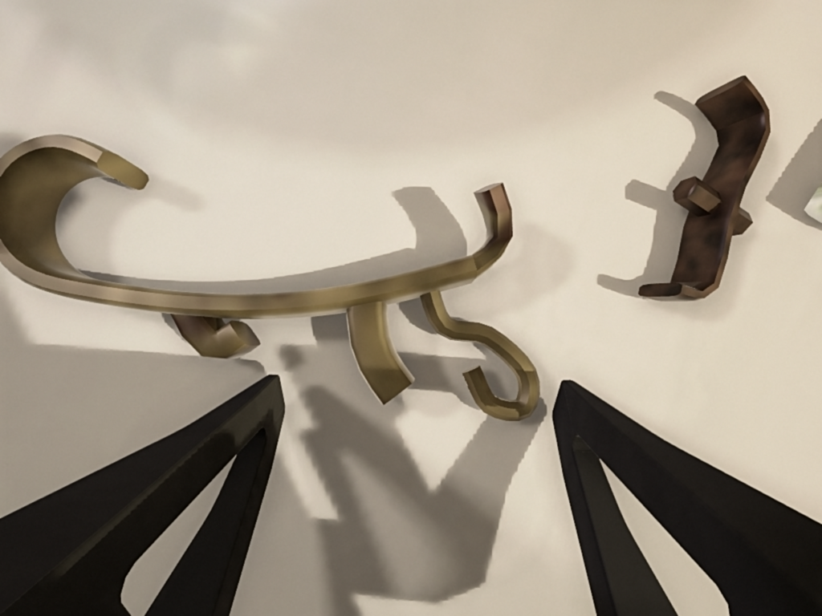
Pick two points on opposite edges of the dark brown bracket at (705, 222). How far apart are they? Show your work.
Actual size ≈ 6.5 cm
Endpoints: (682, 301), (749, 79)
Apparent size = √((749 - 682)² + (301 - 79)²) = 232 px
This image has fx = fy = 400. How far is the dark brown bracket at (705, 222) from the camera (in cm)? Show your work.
Distance = focal length × actual size / apparent size = 400 × 6.5 / 232 = 11.2 cm
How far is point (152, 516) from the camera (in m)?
0.06
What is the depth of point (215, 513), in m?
0.09
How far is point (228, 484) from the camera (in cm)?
9.7
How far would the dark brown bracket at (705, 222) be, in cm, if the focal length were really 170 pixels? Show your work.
Distance = focal length × actual size / apparent size = 170 × 6.5 / 232 = 4.8 cm
